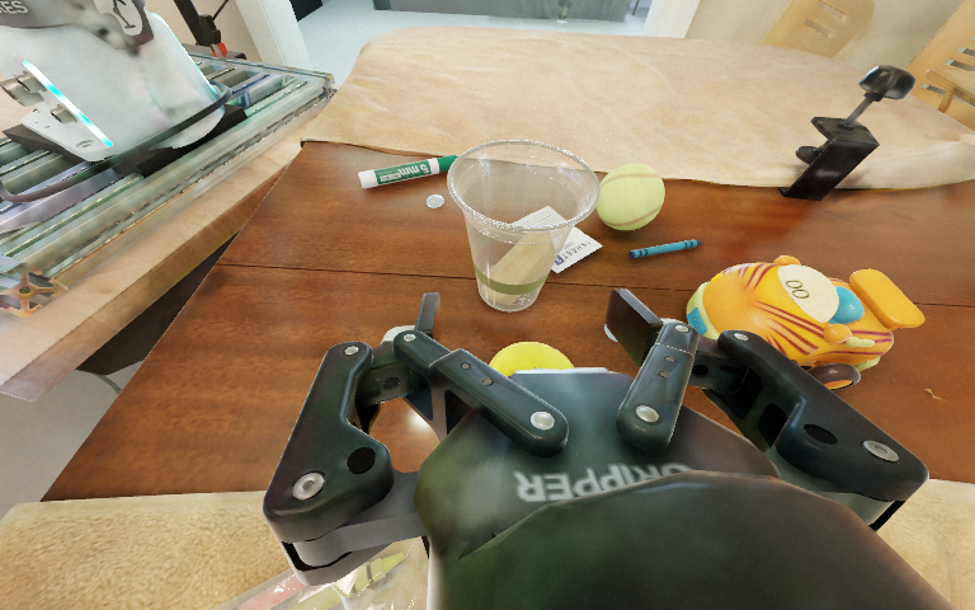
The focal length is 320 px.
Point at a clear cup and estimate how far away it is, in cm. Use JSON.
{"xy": [549, 193], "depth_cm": 24.0}
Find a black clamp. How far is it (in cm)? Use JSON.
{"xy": [852, 153], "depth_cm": 33.7}
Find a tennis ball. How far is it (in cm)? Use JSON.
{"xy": [631, 192], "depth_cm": 29.1}
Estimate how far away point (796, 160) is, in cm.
41.7
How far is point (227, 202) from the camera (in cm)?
39.0
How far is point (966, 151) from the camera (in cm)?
39.8
